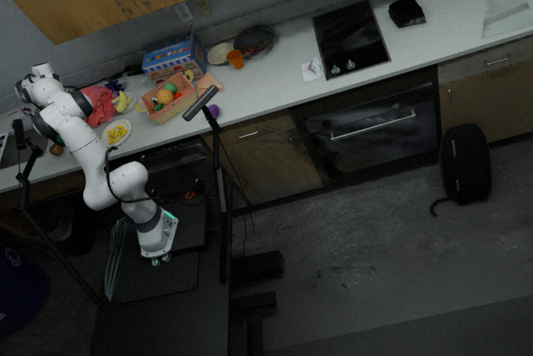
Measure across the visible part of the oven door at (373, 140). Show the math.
Real size ≈ 63.4 cm
Edges: (319, 156), (435, 123)
Size in the image = √((435 - 319)² + (156 - 123)²) = 121 px
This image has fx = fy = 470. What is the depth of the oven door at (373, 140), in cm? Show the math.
Distance from the camera = focal length · real size / size in the image = 470 · 63.4 / 121 = 246.3 cm
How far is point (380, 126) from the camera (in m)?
2.342
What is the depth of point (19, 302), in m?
2.887
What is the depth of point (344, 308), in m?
2.489
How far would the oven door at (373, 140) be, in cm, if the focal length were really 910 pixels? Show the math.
Distance from the camera = focal length · real size / size in the image = 910 · 63.4 / 121 = 476.8 cm
